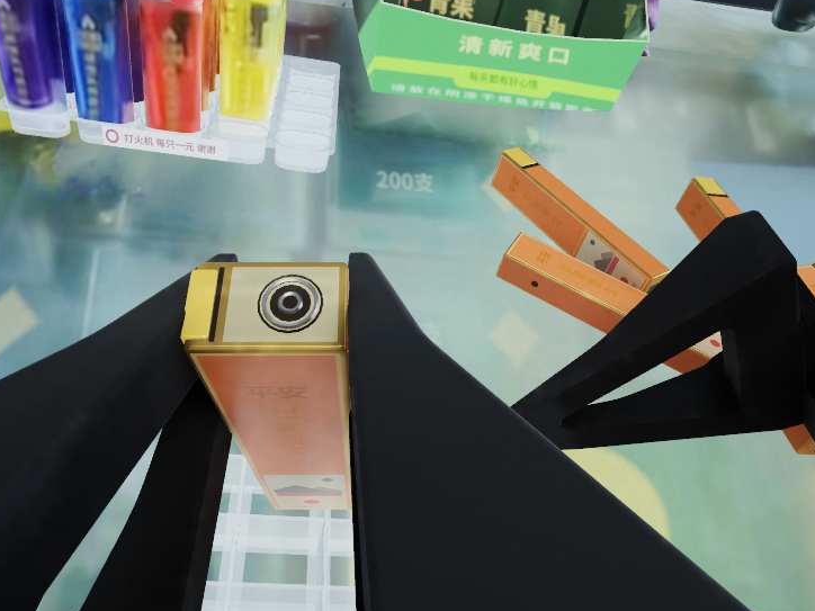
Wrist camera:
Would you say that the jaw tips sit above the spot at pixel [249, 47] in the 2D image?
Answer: No.
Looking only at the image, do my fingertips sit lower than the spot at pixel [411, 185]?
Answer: Yes.
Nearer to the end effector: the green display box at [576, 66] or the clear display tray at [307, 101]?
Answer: The clear display tray.
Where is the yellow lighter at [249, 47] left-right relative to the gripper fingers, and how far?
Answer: Left by 3.5 cm.
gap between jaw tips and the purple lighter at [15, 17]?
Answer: 18.7 cm.
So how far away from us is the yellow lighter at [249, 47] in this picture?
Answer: 25.2 cm.
